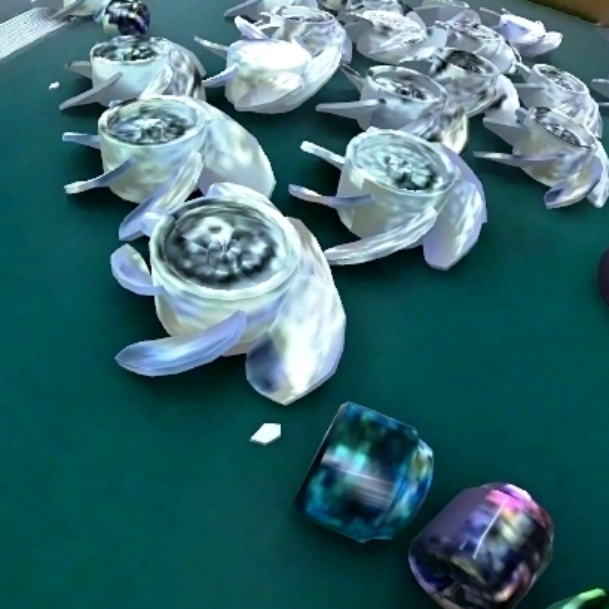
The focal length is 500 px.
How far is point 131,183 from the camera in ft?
0.368

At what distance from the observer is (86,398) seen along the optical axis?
83 millimetres

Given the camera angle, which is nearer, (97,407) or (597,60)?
(97,407)

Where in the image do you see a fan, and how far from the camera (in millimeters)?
(274, 77), 144 millimeters

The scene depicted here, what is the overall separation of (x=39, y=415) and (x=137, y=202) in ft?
0.197

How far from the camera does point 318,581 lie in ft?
0.228

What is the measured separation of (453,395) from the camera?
0.095 meters

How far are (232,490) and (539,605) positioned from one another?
2.23 inches

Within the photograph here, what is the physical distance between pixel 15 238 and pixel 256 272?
0.200ft

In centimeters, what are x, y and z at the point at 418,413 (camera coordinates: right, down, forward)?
(2.1, 2.1, 9.2)

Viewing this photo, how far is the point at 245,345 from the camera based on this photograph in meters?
0.092

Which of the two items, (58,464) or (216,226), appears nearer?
(58,464)

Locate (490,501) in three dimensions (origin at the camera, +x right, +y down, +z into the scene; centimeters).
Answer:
(2.7, 2.8, 6.4)

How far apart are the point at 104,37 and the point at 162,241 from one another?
0.523 ft

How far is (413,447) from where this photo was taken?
67 millimetres

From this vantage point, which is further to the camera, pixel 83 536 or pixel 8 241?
pixel 8 241

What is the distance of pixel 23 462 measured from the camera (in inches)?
2.84

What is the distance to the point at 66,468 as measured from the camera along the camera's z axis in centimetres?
7.4
